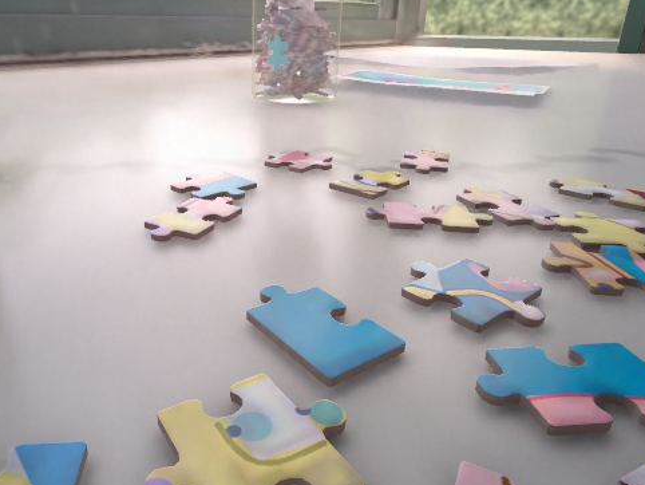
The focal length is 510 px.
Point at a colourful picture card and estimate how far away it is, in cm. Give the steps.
Pixel: (462, 85)
Opposite edges: (342, 74), (543, 92)
Size in pixels = sqrt((543 - 342)**2 + (92 - 74)**2) = 202 px
Actual size ~ 15.0 cm
Distance from the camera = focal length * actual size / size in pixels = 510 * 15.0 / 202 = 37.9 cm
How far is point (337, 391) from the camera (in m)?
0.07
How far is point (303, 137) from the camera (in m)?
0.21
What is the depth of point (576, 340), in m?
0.08
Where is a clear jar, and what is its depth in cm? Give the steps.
Pixel: (295, 15)
Opposite edges: (252, 29), (340, 30)
Size in pixels = sqrt((340 - 252)**2 + (30 - 29)**2) = 88 px
Actual size ~ 5.1 cm
Distance from the camera = focal length * actual size / size in pixels = 510 * 5.1 / 88 = 29.6 cm
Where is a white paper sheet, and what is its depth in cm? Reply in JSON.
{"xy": [452, 62], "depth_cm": 59.9}
